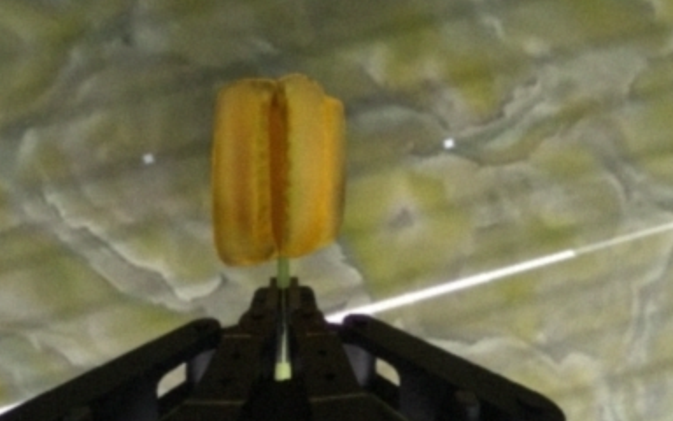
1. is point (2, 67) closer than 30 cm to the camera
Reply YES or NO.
YES.
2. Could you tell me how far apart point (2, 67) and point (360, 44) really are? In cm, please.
21
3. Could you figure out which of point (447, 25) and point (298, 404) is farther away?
point (447, 25)
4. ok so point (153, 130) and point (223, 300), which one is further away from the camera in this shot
point (223, 300)
